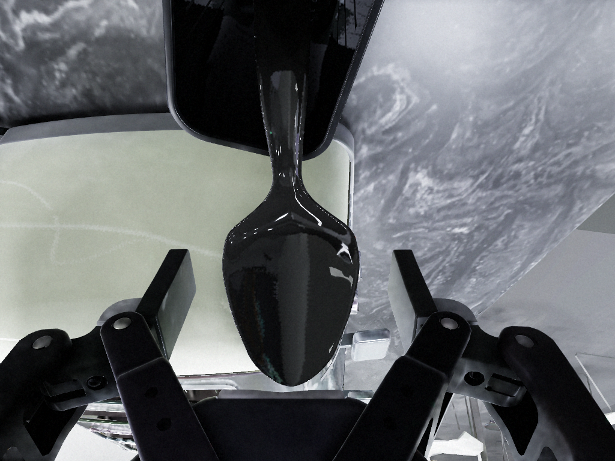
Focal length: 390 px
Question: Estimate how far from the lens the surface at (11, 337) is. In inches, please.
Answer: 7.1 inches

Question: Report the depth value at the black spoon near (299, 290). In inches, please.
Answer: 6.7 inches

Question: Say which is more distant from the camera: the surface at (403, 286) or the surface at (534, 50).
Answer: The surface at (534, 50)

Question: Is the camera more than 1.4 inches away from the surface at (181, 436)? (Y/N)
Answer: Y

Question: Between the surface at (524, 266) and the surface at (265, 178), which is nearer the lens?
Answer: The surface at (265, 178)

